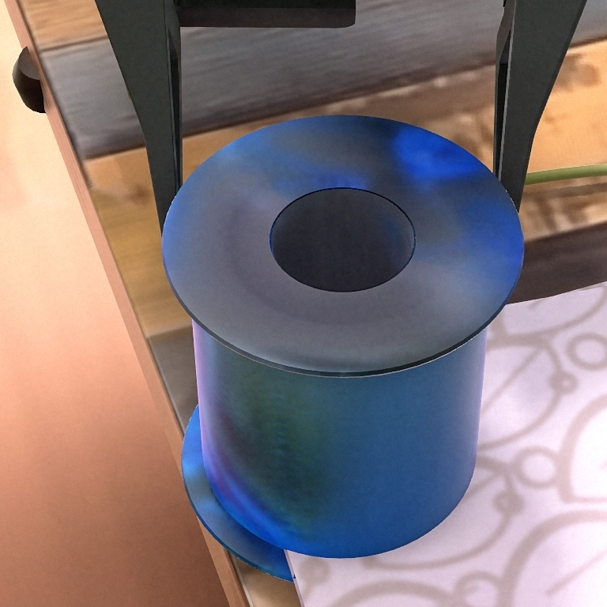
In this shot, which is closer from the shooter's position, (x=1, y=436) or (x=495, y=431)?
(x=495, y=431)

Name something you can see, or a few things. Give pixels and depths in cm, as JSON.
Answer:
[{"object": "green flower stem", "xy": [560, 174], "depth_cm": 61.8}, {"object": "blue spool", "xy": [348, 312], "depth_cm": 46.1}]

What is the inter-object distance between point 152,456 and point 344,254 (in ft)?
3.015

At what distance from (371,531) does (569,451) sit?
0.067m

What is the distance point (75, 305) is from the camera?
150.8cm

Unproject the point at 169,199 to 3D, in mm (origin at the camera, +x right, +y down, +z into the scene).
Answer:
(-36, -28, 523)

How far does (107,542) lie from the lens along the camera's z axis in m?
1.359

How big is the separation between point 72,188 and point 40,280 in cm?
10.4

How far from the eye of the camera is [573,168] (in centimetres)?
61.9

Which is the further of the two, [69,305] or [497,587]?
[69,305]

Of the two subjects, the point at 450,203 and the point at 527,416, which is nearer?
the point at 450,203

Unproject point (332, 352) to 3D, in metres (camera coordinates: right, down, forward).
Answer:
(0.007, 0.011, 0.451)

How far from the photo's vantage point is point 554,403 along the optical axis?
0.550 metres

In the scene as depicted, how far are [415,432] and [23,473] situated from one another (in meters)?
0.950

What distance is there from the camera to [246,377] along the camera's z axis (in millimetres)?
472

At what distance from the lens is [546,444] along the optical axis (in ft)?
1.773

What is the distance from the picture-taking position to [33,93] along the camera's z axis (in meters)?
0.679

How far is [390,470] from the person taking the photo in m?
0.489
